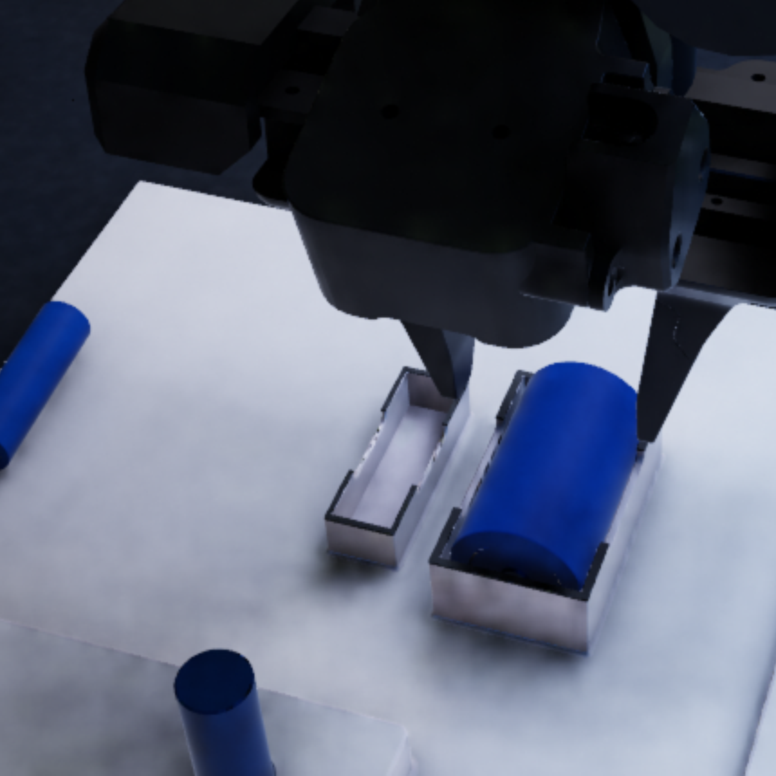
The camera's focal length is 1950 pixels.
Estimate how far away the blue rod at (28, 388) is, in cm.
50.4
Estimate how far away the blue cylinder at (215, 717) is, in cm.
38.5
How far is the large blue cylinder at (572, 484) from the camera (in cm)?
46.9
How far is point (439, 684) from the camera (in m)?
0.45
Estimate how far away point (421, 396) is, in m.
0.52
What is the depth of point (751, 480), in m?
0.50
